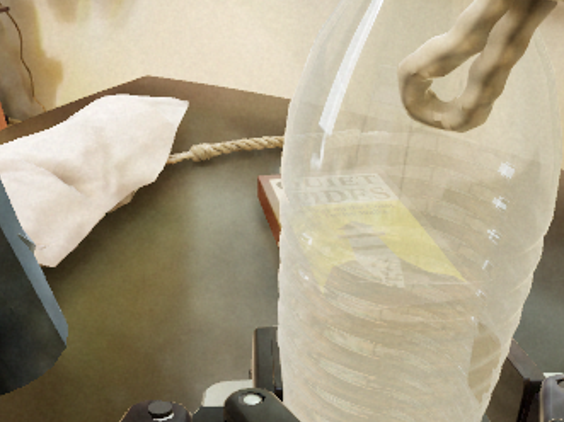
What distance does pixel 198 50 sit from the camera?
123.6cm

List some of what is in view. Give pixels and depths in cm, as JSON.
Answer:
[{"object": "twisted rope", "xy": [196, 152], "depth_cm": 52.2}]

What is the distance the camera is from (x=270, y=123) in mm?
633

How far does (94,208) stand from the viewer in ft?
1.288

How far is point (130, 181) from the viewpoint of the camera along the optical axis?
0.430 metres

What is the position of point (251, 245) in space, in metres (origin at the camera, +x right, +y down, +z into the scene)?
(-0.022, 0.025, 0.400)

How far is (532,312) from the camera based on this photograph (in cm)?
33.7

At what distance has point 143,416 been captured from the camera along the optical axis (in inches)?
4.09

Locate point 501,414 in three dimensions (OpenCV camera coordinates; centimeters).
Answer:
(5.8, 5.1, 13.4)

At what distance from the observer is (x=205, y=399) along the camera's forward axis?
121 mm

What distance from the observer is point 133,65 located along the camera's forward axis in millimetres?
1359
